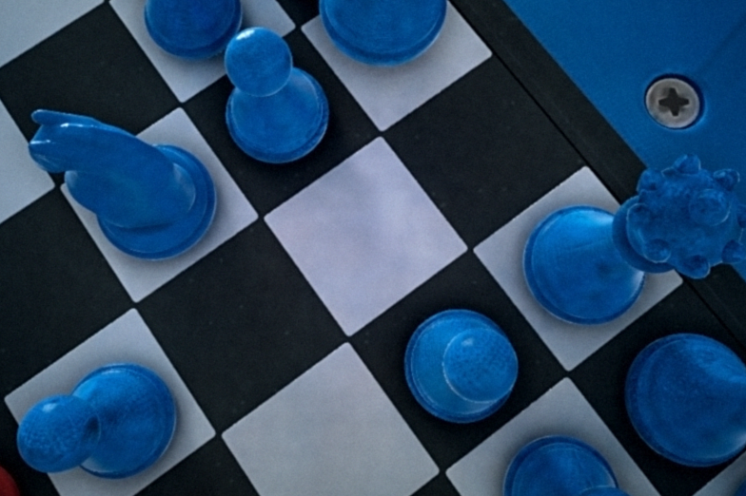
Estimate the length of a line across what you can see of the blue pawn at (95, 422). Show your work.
True size ≈ 1.4 cm
Opposite edges: (75, 387), (127, 477)
Apparent size = √((127 - 75)² + (477 - 387)²) = 104 px
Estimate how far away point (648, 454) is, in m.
0.086
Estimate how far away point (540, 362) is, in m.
0.089
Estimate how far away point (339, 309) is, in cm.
9.0
